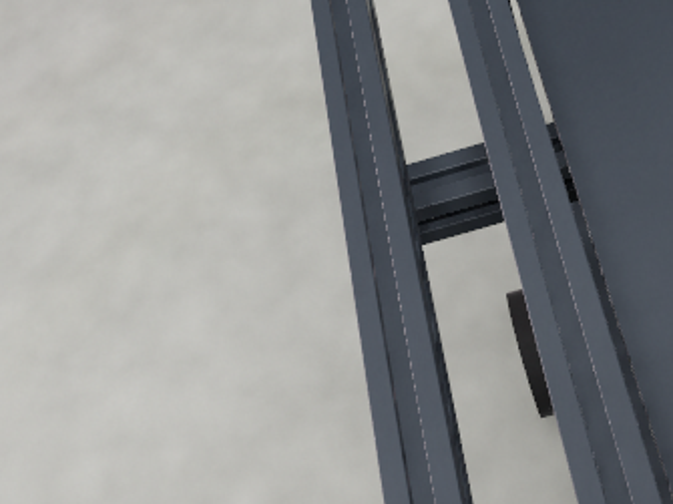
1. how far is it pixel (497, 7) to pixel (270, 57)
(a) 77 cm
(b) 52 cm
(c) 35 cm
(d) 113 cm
d
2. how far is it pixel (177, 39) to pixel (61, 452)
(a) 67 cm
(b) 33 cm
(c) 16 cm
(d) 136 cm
a
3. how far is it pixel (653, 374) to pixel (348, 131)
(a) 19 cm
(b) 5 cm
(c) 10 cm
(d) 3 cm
a
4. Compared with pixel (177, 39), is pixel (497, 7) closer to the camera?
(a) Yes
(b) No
a
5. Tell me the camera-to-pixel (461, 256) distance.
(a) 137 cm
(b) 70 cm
a
